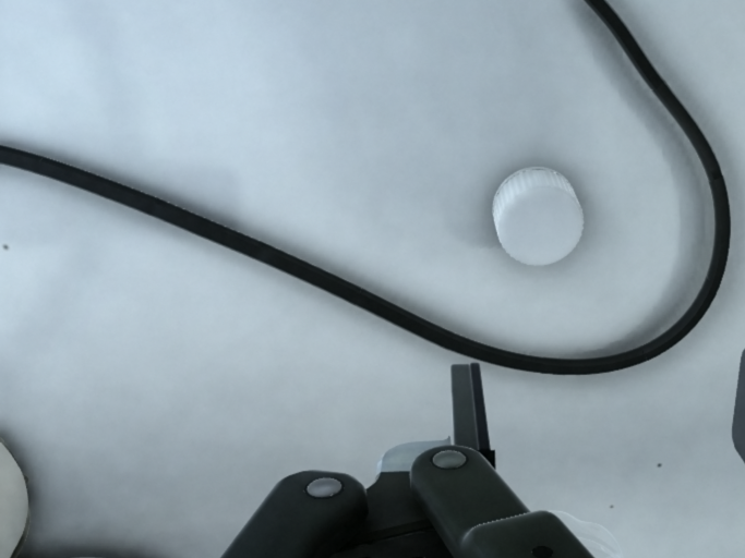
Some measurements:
Distance and direction, both horizontal and vertical, from the gripper's aim to the spot at column 724, row 144?
A: 57 mm to the left, 33 mm down
B: 57 mm to the right, 33 mm down
C: 57 mm to the right, 33 mm up
D: 57 mm to the left, 33 mm up
=> C
Would moving the gripper 80 mm in its pointing direction leave it still before the spot at column 333, row 128?
A: Yes
B: No
=> A
I want to know how far the black power cord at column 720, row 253 is from the camera.
A: 268 mm
B: 151 mm
=> A
